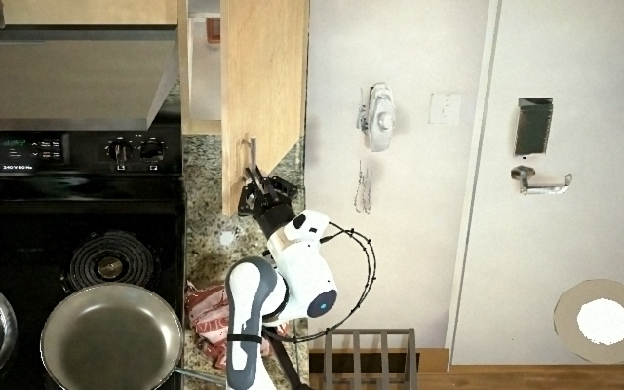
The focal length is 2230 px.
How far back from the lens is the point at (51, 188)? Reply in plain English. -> The depth is 5.19m.
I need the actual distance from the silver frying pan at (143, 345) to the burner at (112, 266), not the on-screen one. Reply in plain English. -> Roughly 0.23m.
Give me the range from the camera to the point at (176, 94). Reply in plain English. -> About 5.04m from the camera.
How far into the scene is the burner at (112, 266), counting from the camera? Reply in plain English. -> 5.12m, roughly.
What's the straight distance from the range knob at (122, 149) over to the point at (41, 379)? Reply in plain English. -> Approximately 0.55m.
